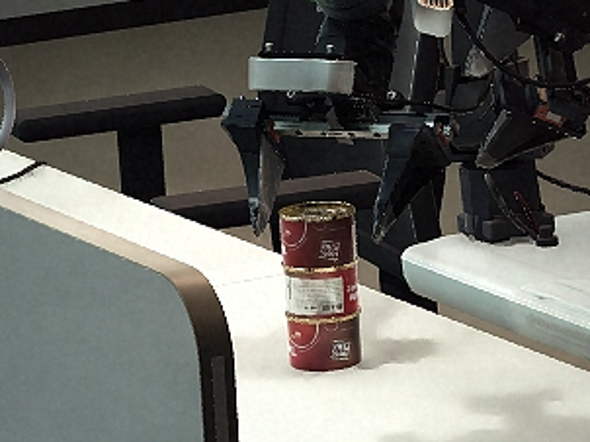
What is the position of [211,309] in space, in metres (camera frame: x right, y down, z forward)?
(-0.033, 0.036, 1.594)

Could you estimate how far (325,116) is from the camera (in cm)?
279.9

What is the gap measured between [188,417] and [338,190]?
242.6cm

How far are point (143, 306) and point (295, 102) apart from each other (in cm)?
121.1

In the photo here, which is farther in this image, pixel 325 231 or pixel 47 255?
pixel 325 231

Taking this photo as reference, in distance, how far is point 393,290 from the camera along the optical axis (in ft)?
14.443

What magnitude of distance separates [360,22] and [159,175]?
1.753 metres

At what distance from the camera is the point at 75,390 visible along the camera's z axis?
1.709 m

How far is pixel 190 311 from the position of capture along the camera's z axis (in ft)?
5.218

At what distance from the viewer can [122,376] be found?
65.37 inches

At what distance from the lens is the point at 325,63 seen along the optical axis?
2.726 metres

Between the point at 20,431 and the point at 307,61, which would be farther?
the point at 307,61

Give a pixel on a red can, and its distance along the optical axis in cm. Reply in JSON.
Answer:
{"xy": [309, 247], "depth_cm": 276.0}

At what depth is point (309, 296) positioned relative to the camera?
2769 millimetres

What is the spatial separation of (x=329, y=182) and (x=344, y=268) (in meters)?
1.287

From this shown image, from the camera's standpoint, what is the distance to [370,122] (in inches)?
111.56

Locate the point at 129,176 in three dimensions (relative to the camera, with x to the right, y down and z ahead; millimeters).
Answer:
(-190, -51, 4548)

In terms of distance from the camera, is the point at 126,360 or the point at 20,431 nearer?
the point at 126,360
